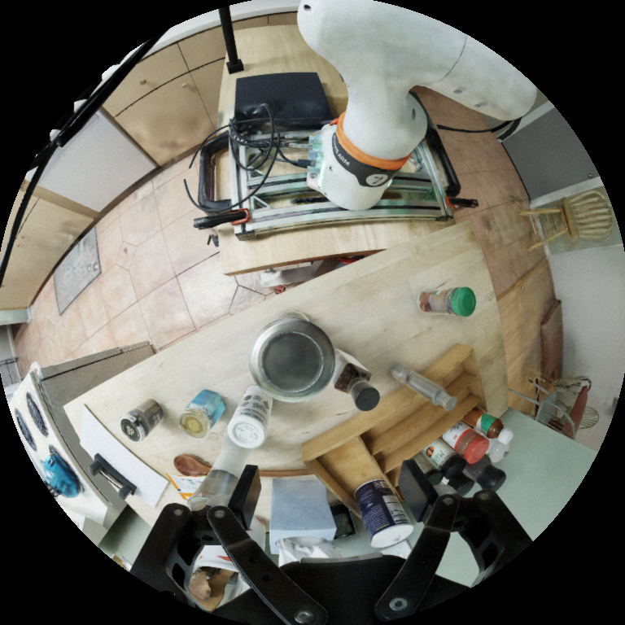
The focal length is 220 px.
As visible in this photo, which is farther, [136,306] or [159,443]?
[136,306]

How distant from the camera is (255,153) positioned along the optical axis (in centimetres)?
40.6

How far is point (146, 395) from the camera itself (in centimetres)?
32.4

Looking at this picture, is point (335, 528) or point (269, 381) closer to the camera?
point (269, 381)

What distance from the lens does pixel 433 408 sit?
337 millimetres

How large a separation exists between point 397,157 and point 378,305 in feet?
0.77

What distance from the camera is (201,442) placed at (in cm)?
33.8

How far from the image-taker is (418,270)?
0.36 m

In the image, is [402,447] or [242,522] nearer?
[242,522]

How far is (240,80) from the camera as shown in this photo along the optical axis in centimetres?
33.3

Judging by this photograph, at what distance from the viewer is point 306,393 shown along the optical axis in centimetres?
15.7

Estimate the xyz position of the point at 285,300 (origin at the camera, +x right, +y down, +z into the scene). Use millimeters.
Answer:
(-43, -18, 341)

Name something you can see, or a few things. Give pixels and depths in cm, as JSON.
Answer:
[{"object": "white salt container", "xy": [249, 421], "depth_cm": 23.4}, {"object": "blue tissue box", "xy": [289, 513], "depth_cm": 26.4}, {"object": "spice jar", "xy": [456, 433], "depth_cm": 31.1}, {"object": "dark small bottle", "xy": [347, 379], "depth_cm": 24.7}, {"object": "canister", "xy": [384, 512], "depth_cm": 26.6}]

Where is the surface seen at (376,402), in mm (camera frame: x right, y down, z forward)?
(66, 92, 206)

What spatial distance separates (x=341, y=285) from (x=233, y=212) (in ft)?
0.79

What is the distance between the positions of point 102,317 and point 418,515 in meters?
1.98

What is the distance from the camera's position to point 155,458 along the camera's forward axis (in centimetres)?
32.9

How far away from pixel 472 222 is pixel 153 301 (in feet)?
8.03
